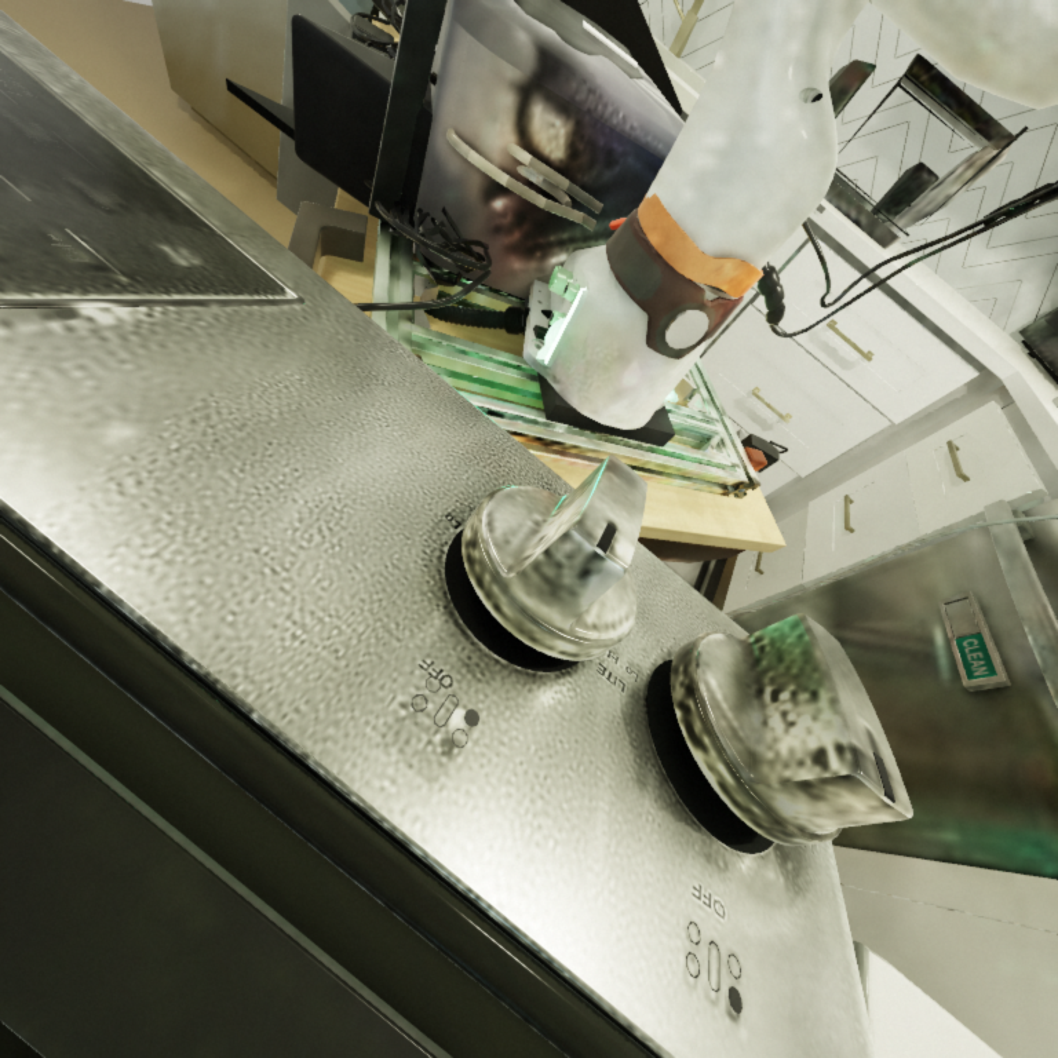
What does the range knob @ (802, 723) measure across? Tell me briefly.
The real width of the range knob @ (802, 723) is roughly 1.7 inches.

